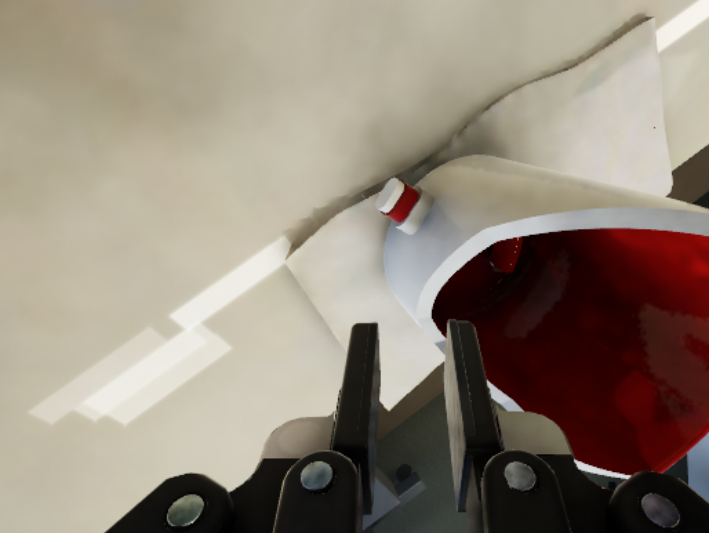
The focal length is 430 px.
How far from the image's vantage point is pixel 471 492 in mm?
74

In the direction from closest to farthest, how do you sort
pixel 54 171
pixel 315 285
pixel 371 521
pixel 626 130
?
pixel 54 171 → pixel 315 285 → pixel 626 130 → pixel 371 521

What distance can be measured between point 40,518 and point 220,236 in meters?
0.15

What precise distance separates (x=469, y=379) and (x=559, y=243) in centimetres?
12.8

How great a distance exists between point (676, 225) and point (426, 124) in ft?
0.33

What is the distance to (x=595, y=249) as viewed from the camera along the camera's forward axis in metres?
0.17

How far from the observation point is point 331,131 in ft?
0.53

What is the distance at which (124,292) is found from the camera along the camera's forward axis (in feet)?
0.54

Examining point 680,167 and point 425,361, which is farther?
point 680,167

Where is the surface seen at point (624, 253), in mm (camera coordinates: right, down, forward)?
(103, -5, 154)

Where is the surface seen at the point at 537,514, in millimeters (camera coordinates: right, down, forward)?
(26, 35, 58)

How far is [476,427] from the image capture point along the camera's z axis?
74 millimetres

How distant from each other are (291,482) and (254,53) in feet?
0.42

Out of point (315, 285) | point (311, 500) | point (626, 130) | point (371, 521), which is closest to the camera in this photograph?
point (311, 500)

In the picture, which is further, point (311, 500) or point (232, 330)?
point (232, 330)

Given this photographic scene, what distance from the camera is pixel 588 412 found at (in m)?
0.15

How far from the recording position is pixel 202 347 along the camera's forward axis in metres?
0.19

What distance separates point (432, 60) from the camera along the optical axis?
16.2cm

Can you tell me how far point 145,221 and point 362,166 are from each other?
0.08 metres

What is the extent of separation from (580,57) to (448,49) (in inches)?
2.57

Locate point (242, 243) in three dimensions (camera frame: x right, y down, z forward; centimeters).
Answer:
(-4.2, -0.8, 17.1)

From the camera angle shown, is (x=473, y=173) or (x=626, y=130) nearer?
(x=473, y=173)

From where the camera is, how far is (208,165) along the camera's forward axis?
0.15 metres
